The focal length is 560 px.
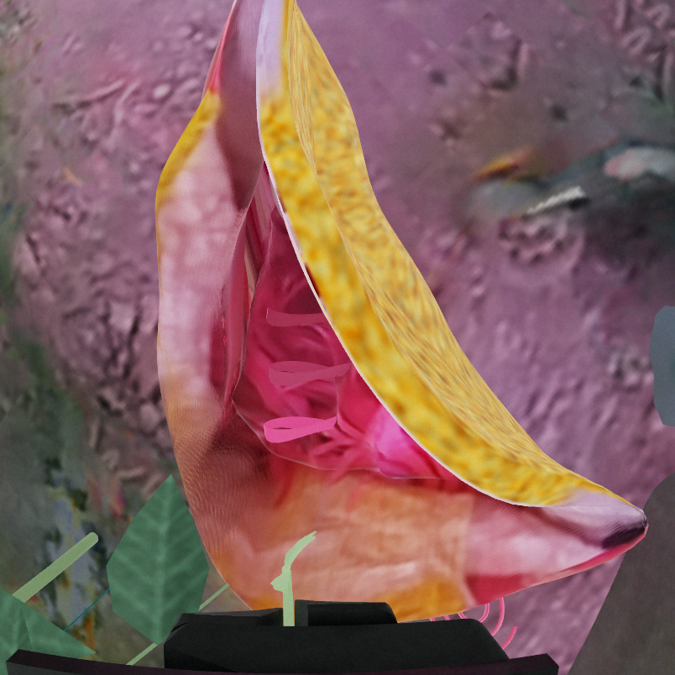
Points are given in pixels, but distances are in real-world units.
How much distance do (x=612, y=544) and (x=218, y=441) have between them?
28.0 centimetres

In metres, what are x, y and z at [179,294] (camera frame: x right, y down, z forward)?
(-0.087, -0.024, 0.296)

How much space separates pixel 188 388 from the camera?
0.349 m

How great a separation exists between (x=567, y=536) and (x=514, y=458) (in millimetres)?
91

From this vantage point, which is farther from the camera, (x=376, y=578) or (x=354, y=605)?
(x=376, y=578)

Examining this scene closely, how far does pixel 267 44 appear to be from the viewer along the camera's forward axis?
18.0 centimetres

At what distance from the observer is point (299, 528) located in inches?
14.46

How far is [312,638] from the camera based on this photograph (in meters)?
0.104

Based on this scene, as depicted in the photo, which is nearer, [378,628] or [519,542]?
[378,628]

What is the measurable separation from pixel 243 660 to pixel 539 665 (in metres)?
0.057

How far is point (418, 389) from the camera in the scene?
0.185m

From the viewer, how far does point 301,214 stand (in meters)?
0.177

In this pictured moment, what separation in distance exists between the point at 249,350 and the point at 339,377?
2.79 inches

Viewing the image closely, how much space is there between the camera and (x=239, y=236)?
39.7 centimetres

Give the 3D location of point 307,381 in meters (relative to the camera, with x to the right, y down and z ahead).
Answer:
(-0.021, 0.031, 0.393)

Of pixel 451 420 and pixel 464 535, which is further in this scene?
pixel 464 535

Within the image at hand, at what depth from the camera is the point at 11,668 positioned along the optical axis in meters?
0.076

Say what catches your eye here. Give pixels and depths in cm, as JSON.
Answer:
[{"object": "folded pink tie", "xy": [287, 379], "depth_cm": 38.1}]
